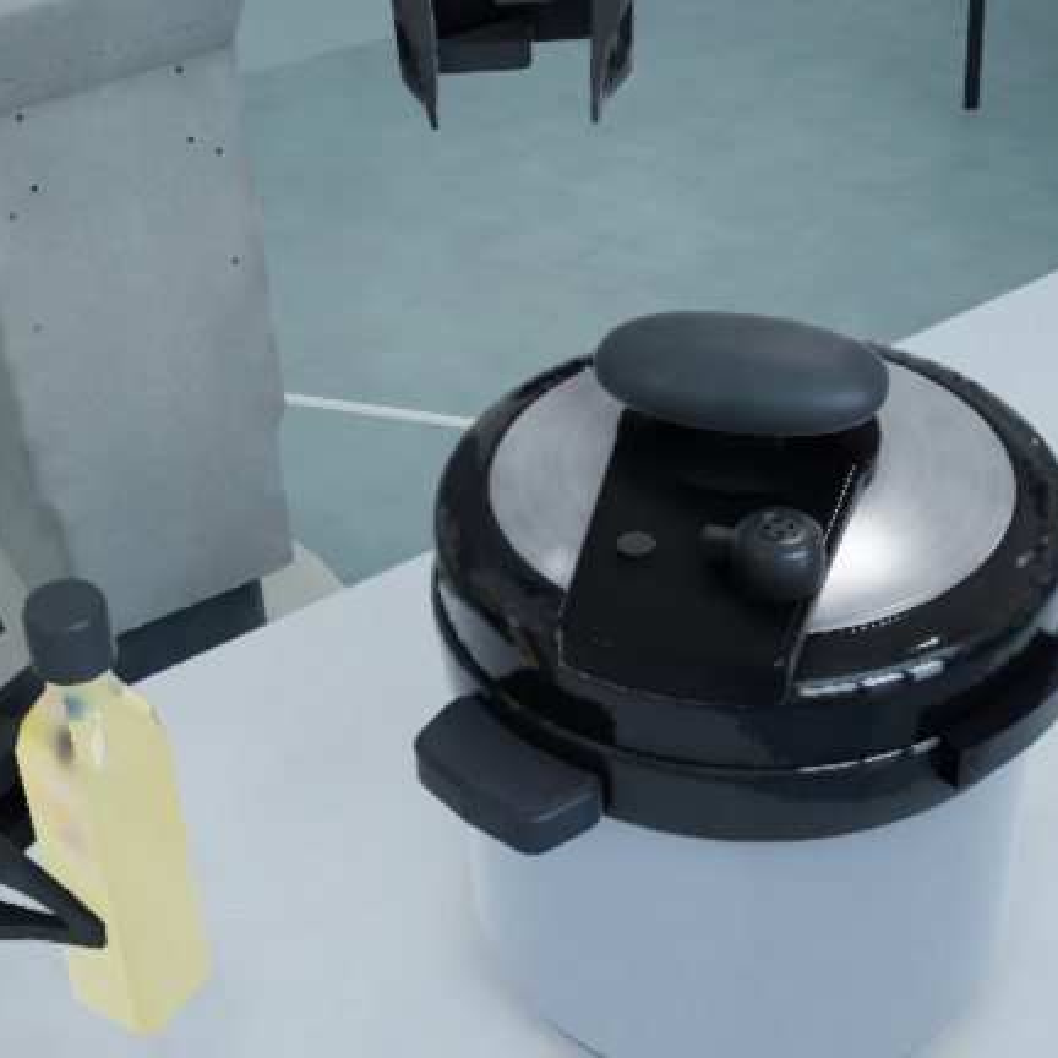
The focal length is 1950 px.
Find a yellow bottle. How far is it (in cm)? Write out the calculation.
Location: (96, 740)
Edges: (48, 871), (186, 838)
Apparent size = sqrt((186 - 48)^2 + (871 - 838)^2) = 142 px
Physical size ≈ 5.4 cm
Distance from the camera = focal length * physical size / apparent size = 1950 * 5.4 / 142 = 74.2 cm
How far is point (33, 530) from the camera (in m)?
1.35
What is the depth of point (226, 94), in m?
1.18
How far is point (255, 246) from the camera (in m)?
1.24
